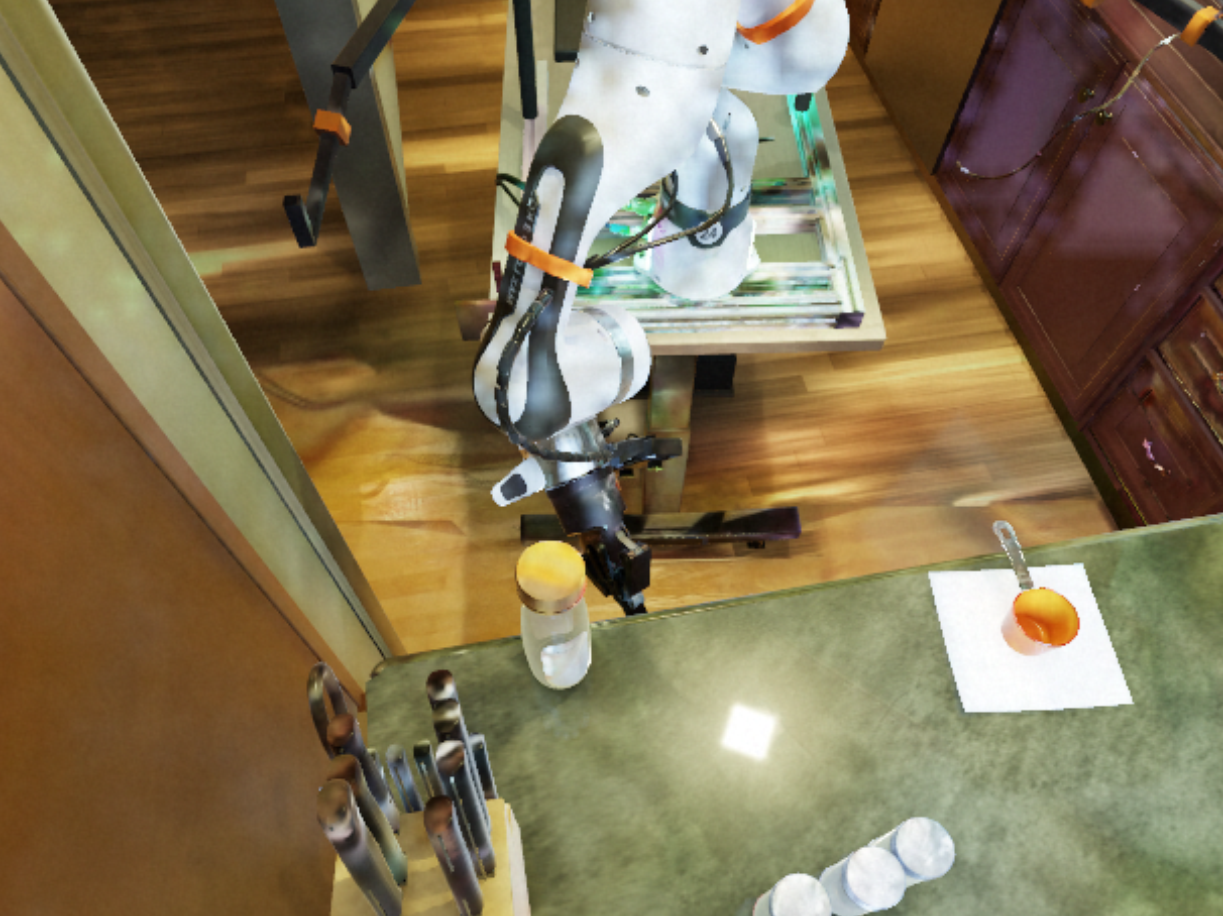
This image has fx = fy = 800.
### Could you tell me the width of the sink door at (1078, 299)? Tell me briefly.
Close to 56.9 cm.

### quick check: the small measuring cup or the sink door at (1078, 299) closer to cam? Tell me briefly.
Closer: the small measuring cup

### Estimate the distance from the camera to the wooden knife block. Tell me briefly.
Estimated at 46.7 cm.

